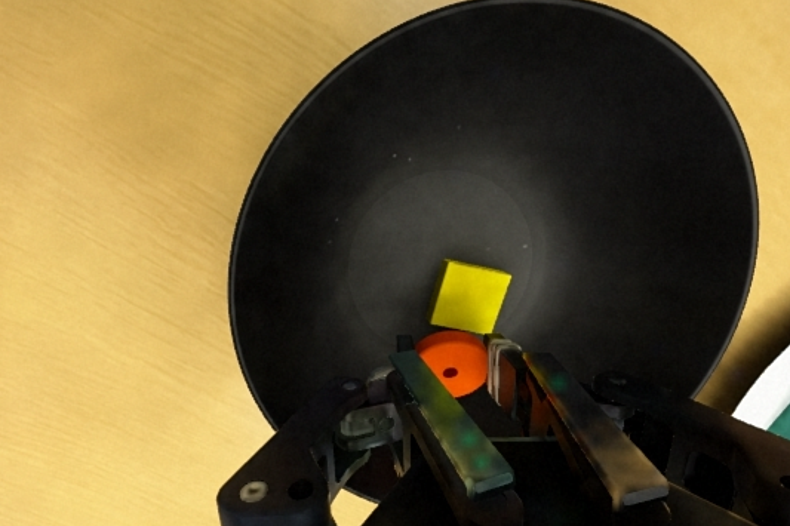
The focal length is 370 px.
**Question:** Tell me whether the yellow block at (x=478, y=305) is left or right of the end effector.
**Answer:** right

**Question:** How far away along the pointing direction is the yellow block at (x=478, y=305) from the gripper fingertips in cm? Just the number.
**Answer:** 1.2

